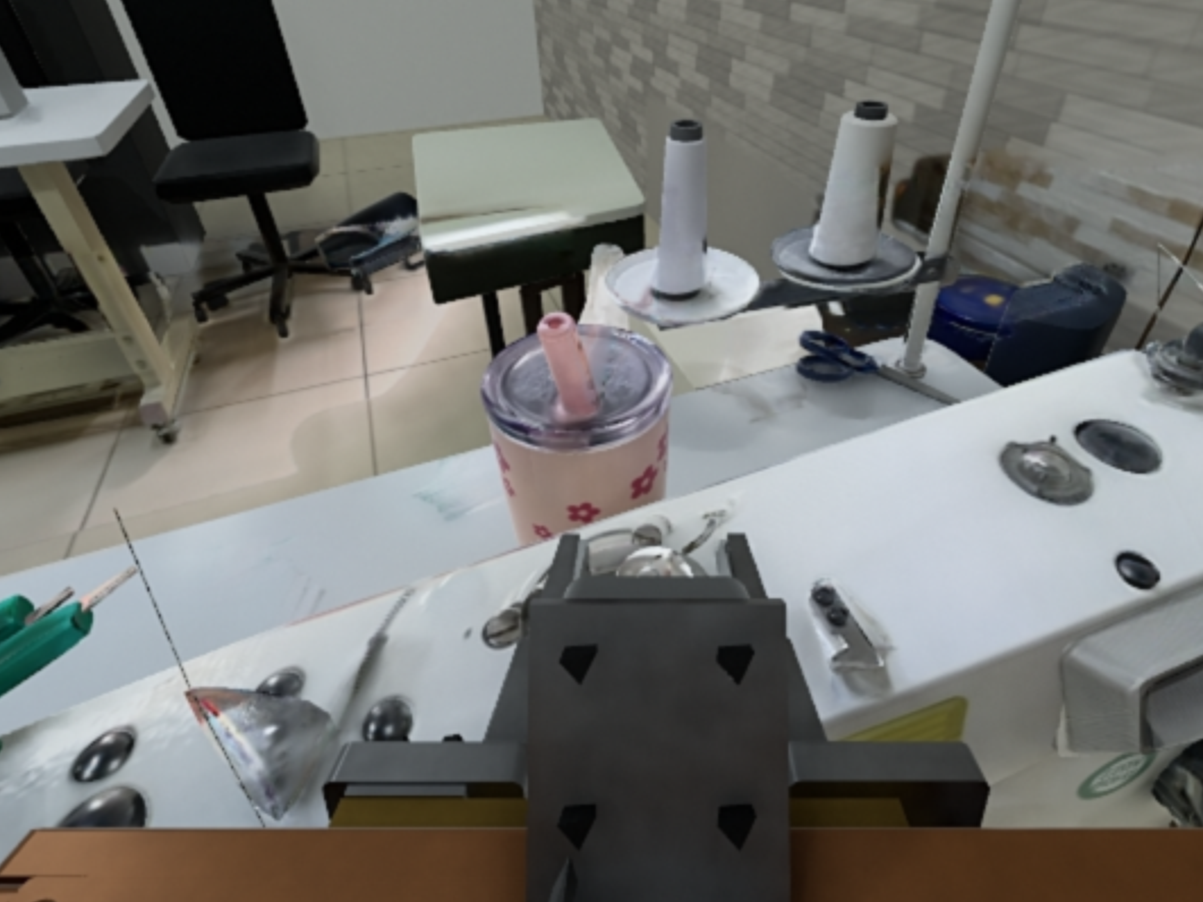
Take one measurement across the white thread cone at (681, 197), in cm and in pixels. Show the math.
Actual span ≈ 12.8 cm
Endpoints: (681, 120), (681, 303)
Span in the image = 303 − 120 = 183 px
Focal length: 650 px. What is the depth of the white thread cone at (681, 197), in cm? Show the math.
Depth = focal length × actual span ÷ span in the image = 650 × 12.8 ÷ 183 = 45.5 cm
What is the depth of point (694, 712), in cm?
6.8
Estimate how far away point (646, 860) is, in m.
0.067
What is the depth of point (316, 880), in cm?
7.4
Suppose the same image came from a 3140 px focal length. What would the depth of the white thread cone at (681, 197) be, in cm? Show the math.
Depth = focal length × actual span ÷ span in the image = 3140 × 12.8 ÷ 183 = 219.6 cm
